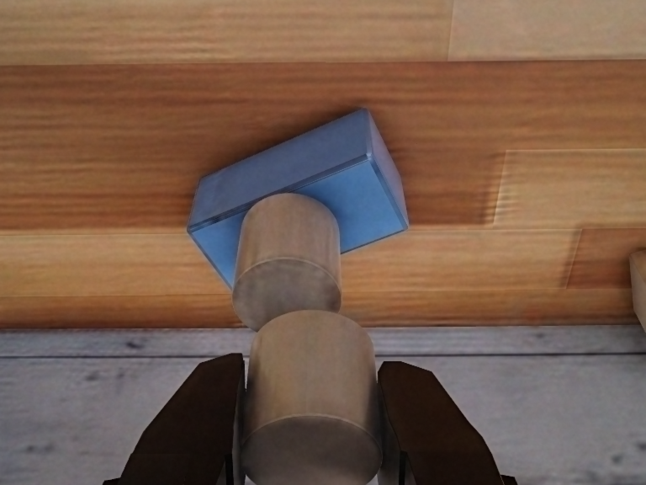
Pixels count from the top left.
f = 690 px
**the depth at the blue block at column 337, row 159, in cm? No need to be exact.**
In camera coordinates, the blue block at column 337, row 159 has a depth of 19 cm.

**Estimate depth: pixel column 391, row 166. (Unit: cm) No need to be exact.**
From the viewpoint of this photo, pixel column 391, row 166 is 21 cm away.

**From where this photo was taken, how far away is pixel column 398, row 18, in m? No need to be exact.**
The estimated depth of pixel column 398, row 18 from the camera is 0.19 m.

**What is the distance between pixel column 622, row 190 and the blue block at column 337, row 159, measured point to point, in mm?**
The actual distance between pixel column 622, row 190 and the blue block at column 337, row 159 is close to 102 mm.

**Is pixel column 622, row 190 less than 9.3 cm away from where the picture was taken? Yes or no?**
No.

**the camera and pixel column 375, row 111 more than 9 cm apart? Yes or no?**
Yes.

